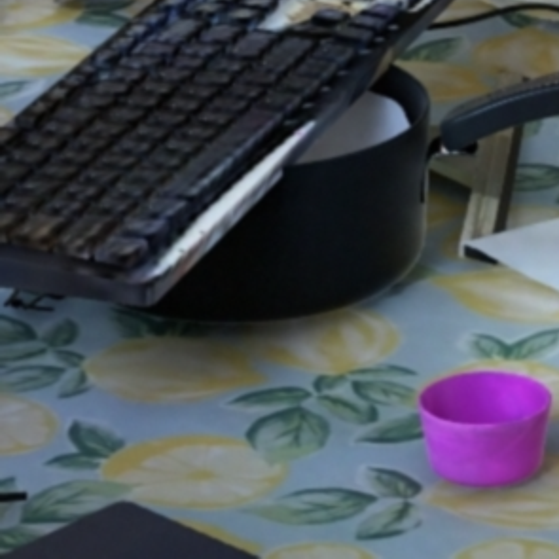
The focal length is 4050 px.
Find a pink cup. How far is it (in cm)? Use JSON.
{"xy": [493, 442], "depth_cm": 174.6}
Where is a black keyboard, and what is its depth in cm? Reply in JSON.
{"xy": [162, 105], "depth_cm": 192.1}
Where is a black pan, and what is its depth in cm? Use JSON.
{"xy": [298, 239], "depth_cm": 190.2}
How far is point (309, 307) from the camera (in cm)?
192.0
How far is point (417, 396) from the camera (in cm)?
184.9
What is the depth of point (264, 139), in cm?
189.3
